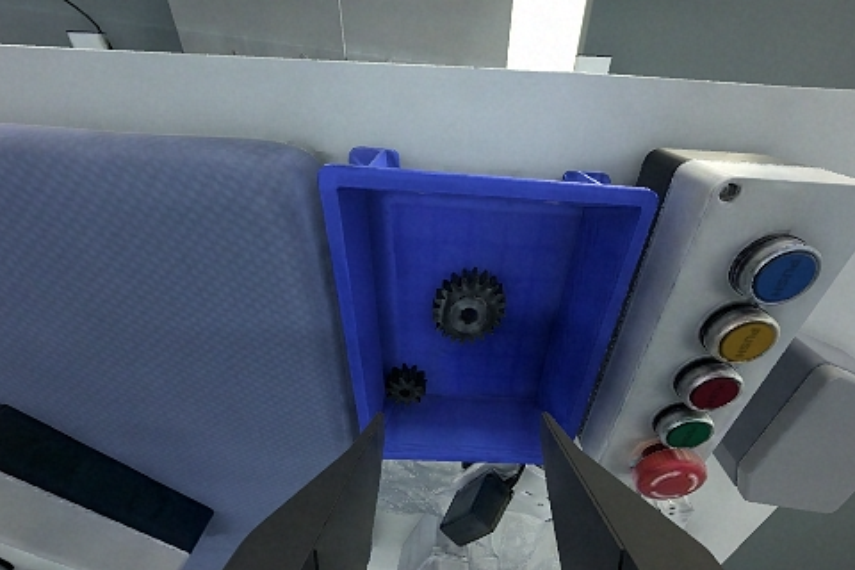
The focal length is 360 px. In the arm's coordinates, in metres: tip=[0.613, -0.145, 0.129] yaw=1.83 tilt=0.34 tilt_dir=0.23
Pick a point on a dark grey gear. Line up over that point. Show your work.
Dark grey gear: at (453, 319)
Spot straight below the gripper: (460, 310)
Error right in the picture ≈ -0.005 m
Error up in the picture ≈ -0.003 m
Picture right, in the arm's axes = (cos(yaw), sin(yaw)) = (cos(1.83), sin(1.83)) = (-0.256, 0.967)
Picture up, in the arm's axes = (-sin(yaw), cos(yaw)) = (-0.967, -0.256)
Move = error right × picture right + error up × picture up = -0.005 × (-0.256, 0.967) + (-0.003) × (-0.967, -0.256) = (0.004, -0.004) m
New position = tip + move = (0.613, -0.145) + (0.004, -0.004) = (0.617, -0.149) m
Distance to move = √(0.004² + (-0.004)²) = 0.006 m
Lined up to begin with (within 0.02 m)? 0.006 < 0.02, so yes
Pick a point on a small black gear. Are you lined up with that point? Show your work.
Small black gear: at (410, 390)
Spot straight below the gripper: (460, 310)
Error right in the picture ≈ -0.037 m
Error up in the picture ≈ -0.067 m
Picture right, in the arm's axes = (cos(yaw), sin(yaw)) = (cos(1.83), sin(1.83)) = (-0.256, 0.967)
Picture up, in the arm's axes = (-sin(yaw), cos(yaw)) = (-0.967, -0.256)
Move = error right × picture right + error up × picture up = -0.037 × (-0.256, 0.967) + (-0.067) × (-0.967, -0.256) = (0.074, -0.019) m
New position = tip + move = (0.613, -0.145) + (0.074, -0.019) = (0.687, -0.164) m
Distance to move = √(0.074² + (-0.019)²) = 0.076 m
Lined up (within 0.02 m)? 0.076 ≥ 0.02, so no
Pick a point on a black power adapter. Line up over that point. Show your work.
Black power adapter: at (474, 517)
Spot straight below the gripper: (460, 310)
Error right in the picture ≈ 0.011 m
Error up in the picture ≈ -0.160 m
Picture right, in the arm's axes = (cos(yaw), sin(yaw)) = (cos(1.83), sin(1.83)) = (-0.256, 0.967)
Picture up, in the arm's axes = (-sin(yaw), cos(yaw)) = (-0.967, -0.256)
Move = error right × picture right + error up × picture up = 0.011 × (-0.256, 0.967) + (-0.160) × (-0.967, -0.256) = (0.152, 0.052) m
New position = tip + move = (0.613, -0.145) + (0.152, 0.052) = (0.765, -0.093) m
Distance to move = √(0.152² + 0.052²) = 0.161 m
Lined up to begin with (within 0.02 m)? 0.161 ≥ 0.02, so no
